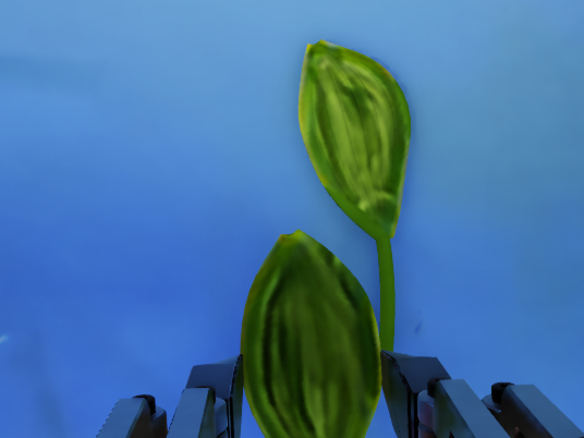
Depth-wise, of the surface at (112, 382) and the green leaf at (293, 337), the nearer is the green leaf at (293, 337).
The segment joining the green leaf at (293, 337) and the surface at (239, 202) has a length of 3.1 inches.
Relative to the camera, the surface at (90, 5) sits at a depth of 12.1 inches.
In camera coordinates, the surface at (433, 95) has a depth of 11.8 inches.
